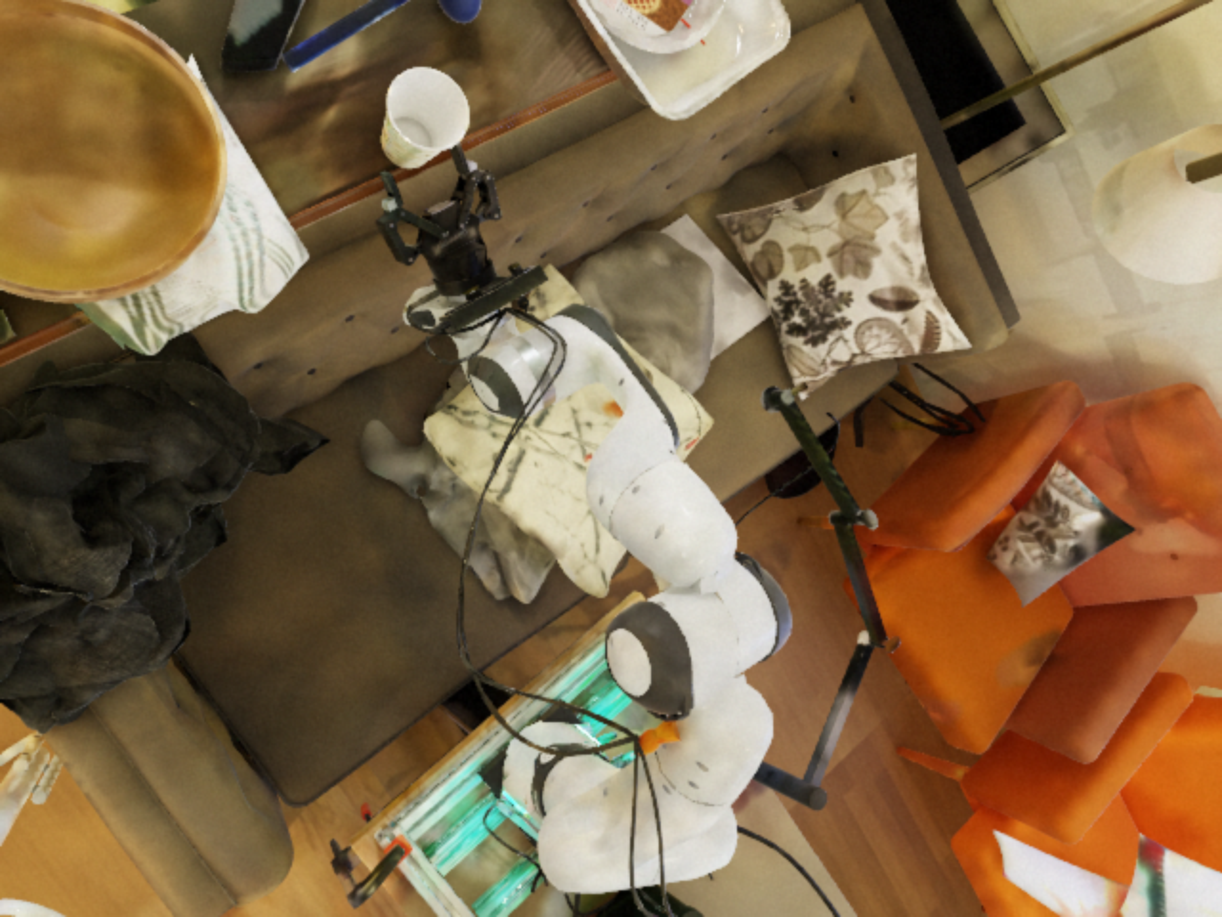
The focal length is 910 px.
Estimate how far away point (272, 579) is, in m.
1.572
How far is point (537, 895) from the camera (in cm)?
147.1
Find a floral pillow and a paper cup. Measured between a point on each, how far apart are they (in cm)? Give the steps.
Floral pillow: at (871, 268), depth ≈ 186.1 cm
Paper cup: at (430, 107), depth ≈ 105.2 cm
Offset in the image plane ≈ 73.8 cm
Depth offset = 186.1 - 105.2 = 80.9 cm
Straight-line distance = √(offset in the image plane² + depth offset²) = √(73.8² + 80.9²) = 109.5 cm
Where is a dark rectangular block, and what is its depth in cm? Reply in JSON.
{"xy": [262, 25], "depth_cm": 98.7}
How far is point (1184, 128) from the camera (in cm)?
180.4
